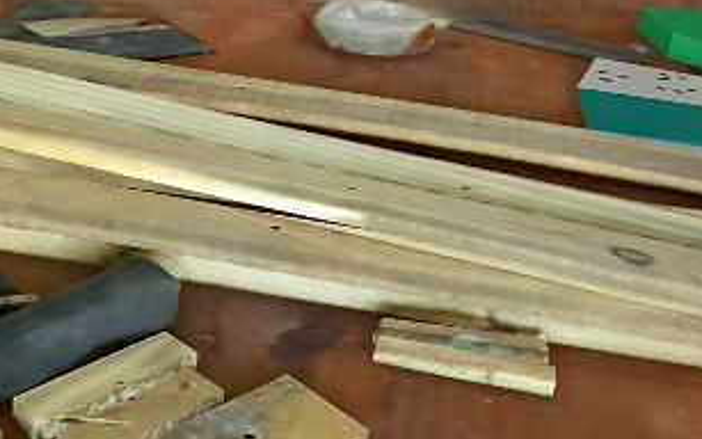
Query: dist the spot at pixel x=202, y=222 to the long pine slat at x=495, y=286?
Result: 13.9 cm
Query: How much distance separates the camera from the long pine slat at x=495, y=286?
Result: 61.6 cm
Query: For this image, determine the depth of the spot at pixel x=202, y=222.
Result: 63.3 cm
